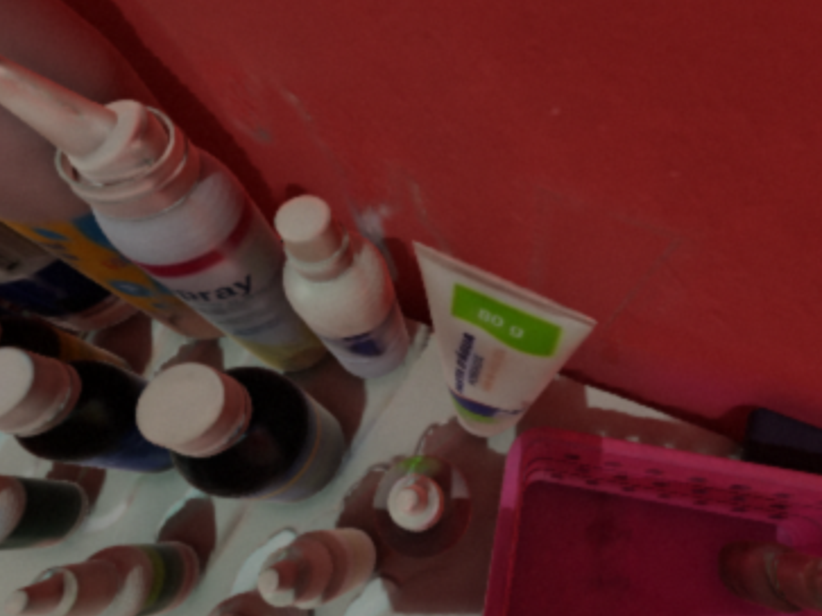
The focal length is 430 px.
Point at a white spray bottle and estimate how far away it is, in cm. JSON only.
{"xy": [200, 241], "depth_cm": 13.8}
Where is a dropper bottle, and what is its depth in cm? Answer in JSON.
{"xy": [343, 549], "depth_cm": 15.7}
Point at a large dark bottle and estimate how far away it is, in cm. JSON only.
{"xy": [268, 465], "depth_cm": 15.5}
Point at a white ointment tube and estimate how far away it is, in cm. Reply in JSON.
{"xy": [503, 379], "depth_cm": 14.4}
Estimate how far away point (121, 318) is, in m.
0.243
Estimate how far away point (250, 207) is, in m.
0.154
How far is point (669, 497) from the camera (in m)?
0.203
